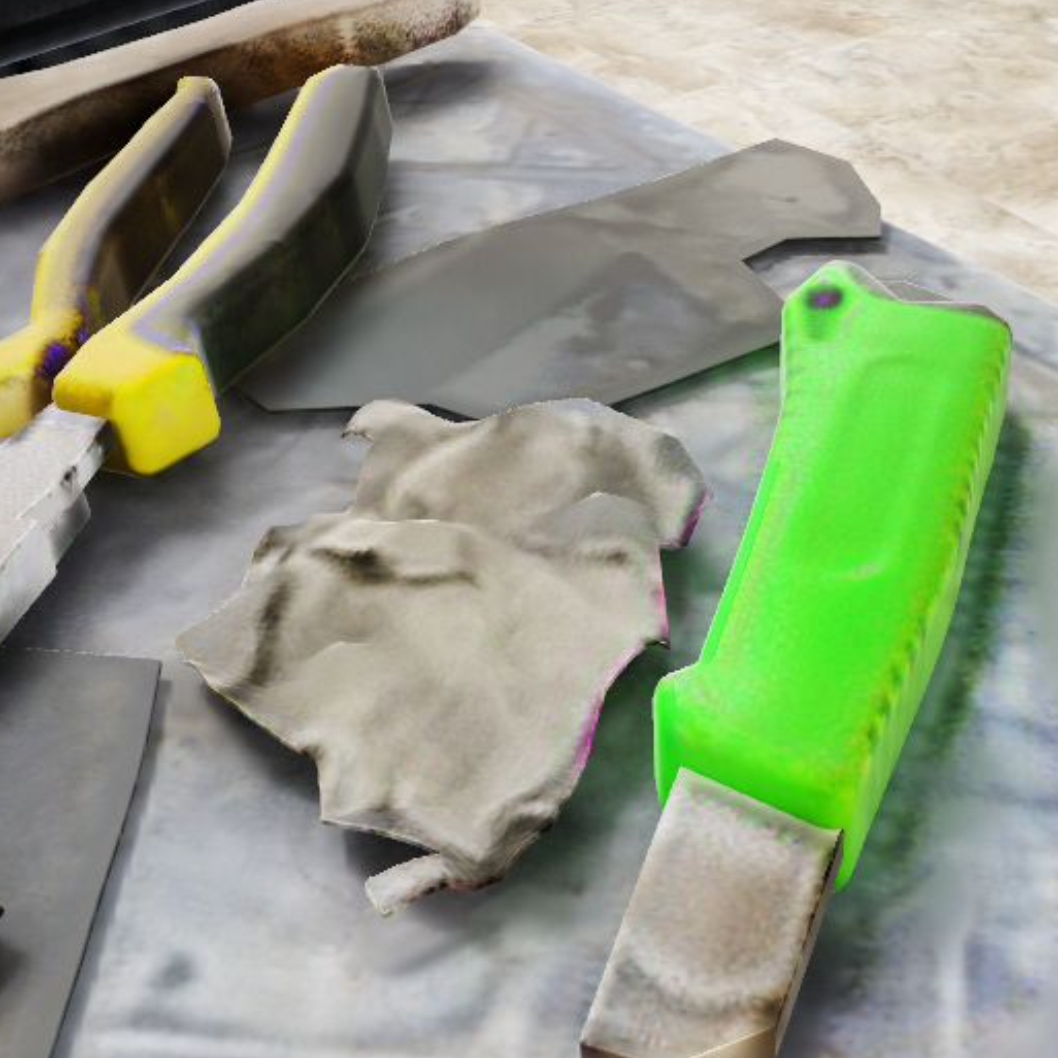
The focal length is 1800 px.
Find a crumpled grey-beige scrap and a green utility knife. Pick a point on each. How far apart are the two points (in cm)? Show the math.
Crumpled grey-beige scrap: pixel (397, 601), depth ≈ 23.0 cm
Green utility knife: pixel (693, 935), depth ≈ 17.9 cm
Difference across the image ≈ 5.0 cm
Depth difference = 23.0 - 17.9 = 5.1 cm
Total distance = √(difference across the image² + depth difference²) = √(5.0² + 5.1²) = 7.1 cm
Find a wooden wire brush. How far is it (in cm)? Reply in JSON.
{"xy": [405, 1], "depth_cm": 38.7}
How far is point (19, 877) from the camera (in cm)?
20.0
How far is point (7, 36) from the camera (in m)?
0.394
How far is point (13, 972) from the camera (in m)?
0.189
